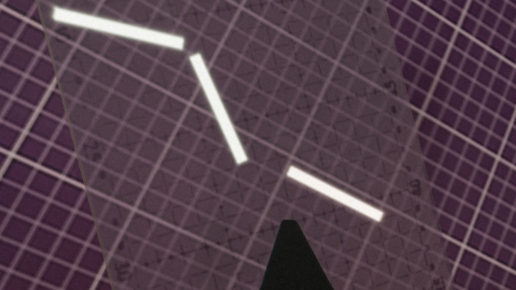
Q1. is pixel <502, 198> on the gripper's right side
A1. yes

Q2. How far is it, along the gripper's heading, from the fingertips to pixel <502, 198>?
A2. approximately 51 mm

